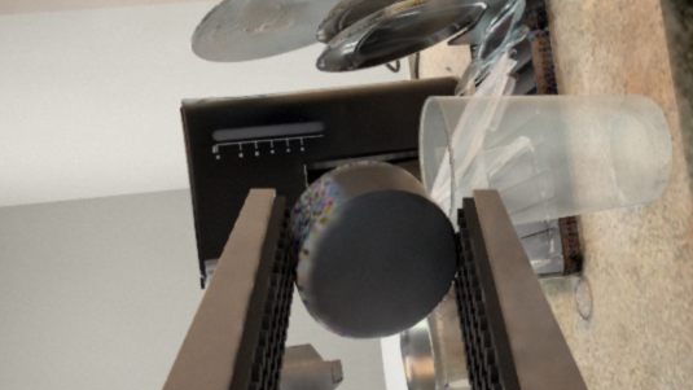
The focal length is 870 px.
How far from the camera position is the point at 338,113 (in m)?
0.948

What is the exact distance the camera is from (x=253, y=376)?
0.114 metres

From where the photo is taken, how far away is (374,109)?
3.131ft

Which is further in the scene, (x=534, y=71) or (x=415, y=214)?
(x=534, y=71)

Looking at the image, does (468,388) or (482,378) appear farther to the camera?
(468,388)

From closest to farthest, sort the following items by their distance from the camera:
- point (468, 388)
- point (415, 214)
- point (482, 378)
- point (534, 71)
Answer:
point (482, 378) → point (415, 214) → point (534, 71) → point (468, 388)

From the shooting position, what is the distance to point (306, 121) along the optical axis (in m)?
0.942

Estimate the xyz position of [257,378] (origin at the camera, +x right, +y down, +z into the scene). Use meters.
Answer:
(-0.012, 0.024, 0.114)

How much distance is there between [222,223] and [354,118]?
18.2 cm

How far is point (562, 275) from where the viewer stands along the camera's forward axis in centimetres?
67.4

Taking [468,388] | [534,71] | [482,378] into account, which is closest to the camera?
[482,378]

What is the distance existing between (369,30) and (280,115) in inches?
8.49

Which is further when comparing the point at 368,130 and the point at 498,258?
the point at 368,130

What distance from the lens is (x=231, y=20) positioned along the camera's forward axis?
0.738 meters

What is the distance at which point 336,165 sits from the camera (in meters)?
0.977

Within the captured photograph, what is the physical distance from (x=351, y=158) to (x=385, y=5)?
221 mm

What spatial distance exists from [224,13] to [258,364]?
61.3 centimetres

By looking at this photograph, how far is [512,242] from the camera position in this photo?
0.458ft

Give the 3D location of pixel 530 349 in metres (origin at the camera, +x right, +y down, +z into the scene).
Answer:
(0.024, 0.020, 0.113)

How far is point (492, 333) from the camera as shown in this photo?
0.118 metres

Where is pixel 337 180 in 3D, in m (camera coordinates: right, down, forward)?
(-0.002, -0.002, 0.150)

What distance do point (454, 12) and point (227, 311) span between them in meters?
0.696

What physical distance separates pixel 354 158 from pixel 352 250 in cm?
80.2
